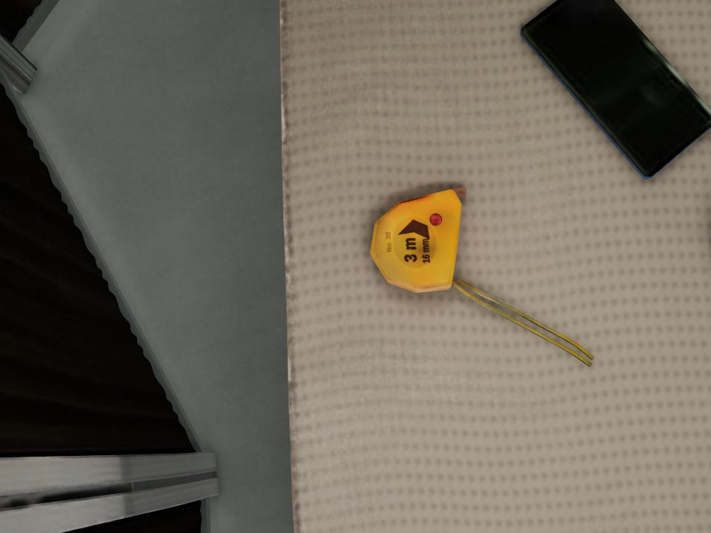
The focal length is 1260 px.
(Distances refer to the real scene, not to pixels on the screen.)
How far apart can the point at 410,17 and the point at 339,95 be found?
0.279ft

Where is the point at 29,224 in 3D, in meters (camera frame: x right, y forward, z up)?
(-0.351, 1.363, 0.046)

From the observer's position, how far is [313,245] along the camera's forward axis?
3.246 feet

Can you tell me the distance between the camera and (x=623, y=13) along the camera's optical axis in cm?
99.4

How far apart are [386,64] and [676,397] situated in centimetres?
34.3

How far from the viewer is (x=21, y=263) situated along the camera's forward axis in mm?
1233

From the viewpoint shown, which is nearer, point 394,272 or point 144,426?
point 394,272

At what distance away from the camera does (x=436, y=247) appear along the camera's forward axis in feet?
3.13

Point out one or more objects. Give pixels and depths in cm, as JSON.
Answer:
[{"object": "orange tape measure", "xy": [413, 262], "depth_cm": 95.4}, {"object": "black smartphone", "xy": [622, 72], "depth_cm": 98.7}]

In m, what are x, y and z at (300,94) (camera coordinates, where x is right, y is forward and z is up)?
(-0.044, 1.006, 0.137)

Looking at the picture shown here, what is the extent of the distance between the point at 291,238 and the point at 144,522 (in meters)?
0.43

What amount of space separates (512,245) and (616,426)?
0.522 feet

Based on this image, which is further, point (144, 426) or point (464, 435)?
point (144, 426)

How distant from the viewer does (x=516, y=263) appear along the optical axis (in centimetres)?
98.0

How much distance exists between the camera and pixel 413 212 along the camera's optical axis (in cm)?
95.9

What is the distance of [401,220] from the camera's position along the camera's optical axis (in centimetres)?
95.9

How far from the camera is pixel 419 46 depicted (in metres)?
1.01

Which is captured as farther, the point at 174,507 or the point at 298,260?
the point at 174,507
